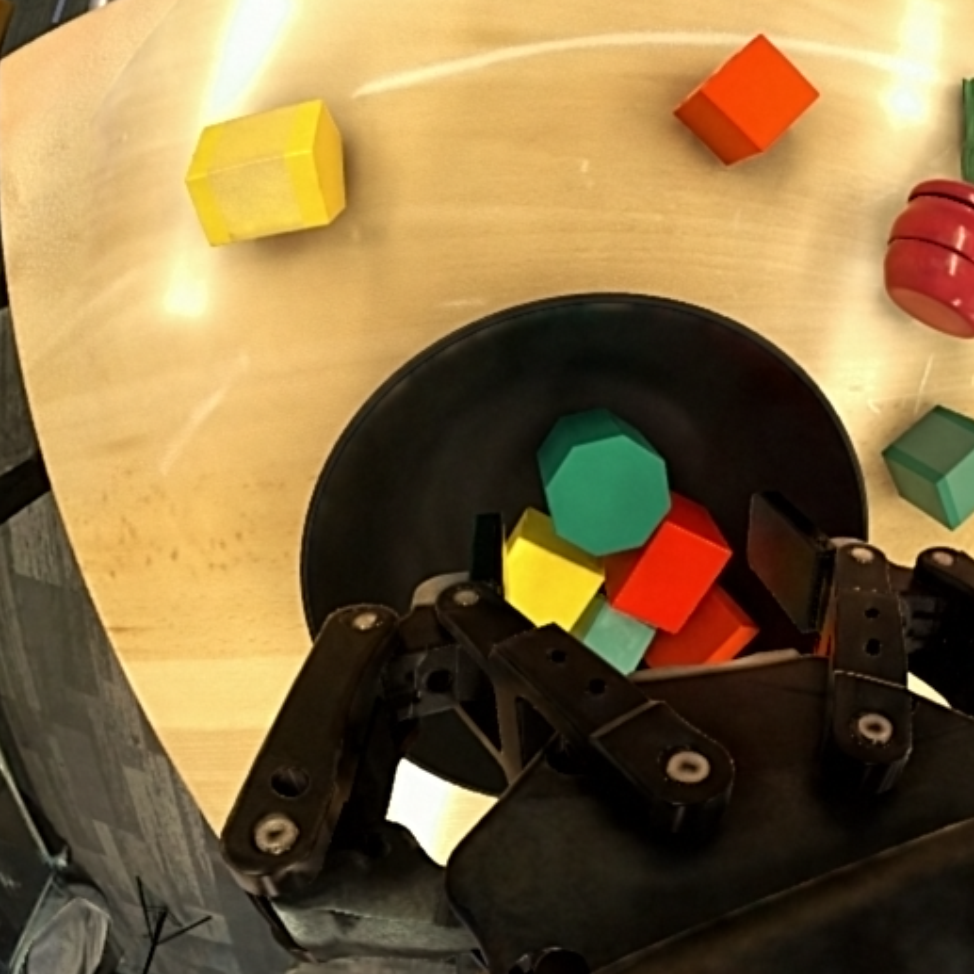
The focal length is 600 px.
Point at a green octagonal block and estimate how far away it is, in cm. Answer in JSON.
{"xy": [613, 473], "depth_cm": 17.8}
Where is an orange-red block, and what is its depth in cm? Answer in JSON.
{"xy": [652, 568], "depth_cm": 19.1}
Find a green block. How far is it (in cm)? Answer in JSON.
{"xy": [944, 483], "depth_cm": 19.3}
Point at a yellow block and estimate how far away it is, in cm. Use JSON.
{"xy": [264, 189], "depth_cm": 14.1}
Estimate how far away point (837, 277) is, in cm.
20.0
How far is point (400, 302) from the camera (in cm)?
19.1
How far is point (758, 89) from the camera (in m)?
0.14
